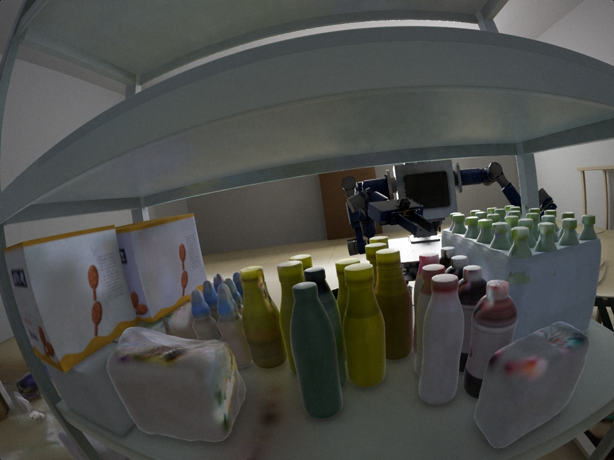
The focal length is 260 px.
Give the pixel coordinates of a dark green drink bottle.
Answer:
(305, 346)

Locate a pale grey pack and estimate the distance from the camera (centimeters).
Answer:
(528,374), 16.4 centimeters

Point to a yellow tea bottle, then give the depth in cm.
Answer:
[274,352], 46.0 cm

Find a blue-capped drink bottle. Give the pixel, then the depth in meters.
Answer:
(205, 331), 0.471 meters

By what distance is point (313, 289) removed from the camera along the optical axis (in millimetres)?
309

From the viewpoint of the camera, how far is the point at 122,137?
165 mm

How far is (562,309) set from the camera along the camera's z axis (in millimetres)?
285

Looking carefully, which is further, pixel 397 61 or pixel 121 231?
pixel 121 231

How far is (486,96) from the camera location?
0.729ft

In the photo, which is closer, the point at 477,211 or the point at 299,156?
the point at 299,156

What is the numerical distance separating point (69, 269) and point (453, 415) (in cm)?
61.0

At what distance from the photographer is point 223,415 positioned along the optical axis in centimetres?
27.9

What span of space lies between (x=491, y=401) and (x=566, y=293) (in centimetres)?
25.7

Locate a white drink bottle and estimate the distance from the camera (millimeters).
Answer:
(442,360), 283 millimeters

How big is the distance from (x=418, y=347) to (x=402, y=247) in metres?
1.046

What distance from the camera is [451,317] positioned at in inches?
10.88

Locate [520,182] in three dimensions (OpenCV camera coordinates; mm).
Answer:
(590, -131, 556)

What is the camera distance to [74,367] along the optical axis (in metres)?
0.250

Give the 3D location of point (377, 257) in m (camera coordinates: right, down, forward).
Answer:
(0.120, 0.047, 0.438)

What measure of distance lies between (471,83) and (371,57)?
6.7 cm

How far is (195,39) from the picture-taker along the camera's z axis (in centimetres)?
57.1

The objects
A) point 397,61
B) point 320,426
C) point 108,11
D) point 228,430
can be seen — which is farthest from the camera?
point 108,11
